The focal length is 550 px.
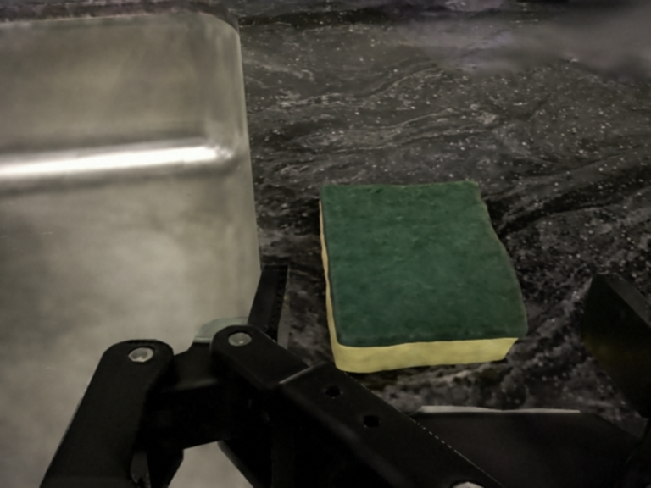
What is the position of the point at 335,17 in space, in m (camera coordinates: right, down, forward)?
(0.007, -0.154, 0.372)

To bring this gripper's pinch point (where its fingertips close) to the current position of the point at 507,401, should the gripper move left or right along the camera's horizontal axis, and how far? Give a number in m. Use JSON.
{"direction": "right", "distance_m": 0.034}

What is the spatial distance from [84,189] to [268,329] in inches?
15.74

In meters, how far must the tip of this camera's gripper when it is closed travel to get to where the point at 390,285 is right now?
0.04

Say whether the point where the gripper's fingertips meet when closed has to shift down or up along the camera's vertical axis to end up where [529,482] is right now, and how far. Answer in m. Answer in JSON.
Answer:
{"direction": "down", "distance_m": 0.024}

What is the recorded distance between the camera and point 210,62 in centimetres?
42.6

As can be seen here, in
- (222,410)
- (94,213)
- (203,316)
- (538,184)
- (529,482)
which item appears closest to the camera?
(529,482)

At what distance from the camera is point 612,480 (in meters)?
0.08

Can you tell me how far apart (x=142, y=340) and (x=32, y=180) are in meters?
0.42

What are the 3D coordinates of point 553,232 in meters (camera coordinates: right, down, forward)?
(0.105, -0.005, 0.253)

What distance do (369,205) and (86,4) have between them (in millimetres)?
281

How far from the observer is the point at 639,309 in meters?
0.14

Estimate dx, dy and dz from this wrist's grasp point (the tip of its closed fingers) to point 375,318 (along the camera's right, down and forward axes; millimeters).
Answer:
(-14, 15, 25)

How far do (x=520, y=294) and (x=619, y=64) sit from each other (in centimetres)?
21.6

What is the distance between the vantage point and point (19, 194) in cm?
46.1

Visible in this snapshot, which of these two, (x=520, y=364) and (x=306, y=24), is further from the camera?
(x=306, y=24)

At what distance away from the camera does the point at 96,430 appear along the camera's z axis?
0.09 metres

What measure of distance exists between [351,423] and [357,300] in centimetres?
11.7

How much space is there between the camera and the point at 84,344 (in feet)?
1.23

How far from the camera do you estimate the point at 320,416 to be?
8.6cm

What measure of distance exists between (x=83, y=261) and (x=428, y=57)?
0.29m

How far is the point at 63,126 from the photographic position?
0.45 meters

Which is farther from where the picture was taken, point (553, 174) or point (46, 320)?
point (46, 320)

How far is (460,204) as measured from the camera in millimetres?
235

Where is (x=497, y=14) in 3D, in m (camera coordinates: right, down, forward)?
(0.118, -0.157, 0.377)

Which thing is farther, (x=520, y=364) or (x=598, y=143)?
(x=598, y=143)

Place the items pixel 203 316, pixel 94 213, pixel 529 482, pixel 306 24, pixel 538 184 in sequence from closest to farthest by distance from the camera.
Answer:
pixel 529 482, pixel 538 184, pixel 306 24, pixel 203 316, pixel 94 213
